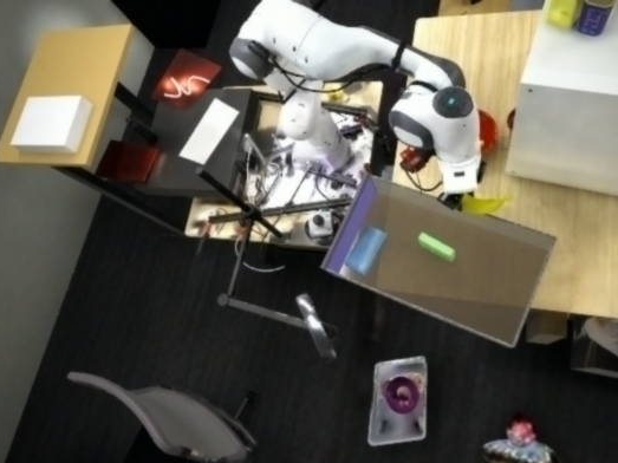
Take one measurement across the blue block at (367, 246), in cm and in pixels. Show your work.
Real span ≈ 13.2 cm
Edge pixels: (354, 270), (378, 229)
Span in the image = √((378 − 354)² + (270 − 229)²) = 48 px
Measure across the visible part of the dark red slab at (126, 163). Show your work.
Real span ≈ 15.8 cm
Edge pixels: (123, 180), (131, 143)
Span in the image = √((131 − 123)² + (180 − 143)²) = 38 px
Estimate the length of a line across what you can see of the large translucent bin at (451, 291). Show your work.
Real span ≈ 52.3 cm
Edge pixels: (344, 217), (535, 293)
Span in the image = √((535 − 344)² + (293 − 217)²) = 206 px
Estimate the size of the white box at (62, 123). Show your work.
Real span ≈ 25.7 cm
Edge pixels: (19, 122), (86, 125)
Span in the image = √((86 − 19)² + (125 − 122)²) = 67 px
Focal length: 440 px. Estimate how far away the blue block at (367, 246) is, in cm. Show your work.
Depth = focal length × real span ÷ span in the image = 440 × 13.2 ÷ 48 = 121.0 cm
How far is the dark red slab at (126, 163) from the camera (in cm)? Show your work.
Depth = focal length × real span ÷ span in the image = 440 × 15.8 ÷ 38 = 182.9 cm
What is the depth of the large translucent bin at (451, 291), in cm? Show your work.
Depth = focal length × real span ÷ span in the image = 440 × 52.3 ÷ 206 = 111.7 cm
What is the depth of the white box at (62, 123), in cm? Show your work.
Depth = focal length × real span ÷ span in the image = 440 × 25.7 ÷ 67 = 168.8 cm
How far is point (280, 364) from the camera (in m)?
2.31
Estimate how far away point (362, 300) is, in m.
2.29
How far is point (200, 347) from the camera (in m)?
2.47
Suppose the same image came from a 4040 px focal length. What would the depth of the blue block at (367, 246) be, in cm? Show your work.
Depth = focal length × real span ÷ span in the image = 4040 × 13.2 ÷ 48 = 1111.0 cm
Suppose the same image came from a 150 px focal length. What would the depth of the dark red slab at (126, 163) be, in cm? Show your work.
Depth = focal length × real span ÷ span in the image = 150 × 15.8 ÷ 38 = 62.4 cm
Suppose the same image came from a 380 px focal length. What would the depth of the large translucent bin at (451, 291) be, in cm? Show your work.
Depth = focal length × real span ÷ span in the image = 380 × 52.3 ÷ 206 = 96.5 cm
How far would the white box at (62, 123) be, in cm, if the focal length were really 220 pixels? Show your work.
Depth = focal length × real span ÷ span in the image = 220 × 25.7 ÷ 67 = 84.4 cm
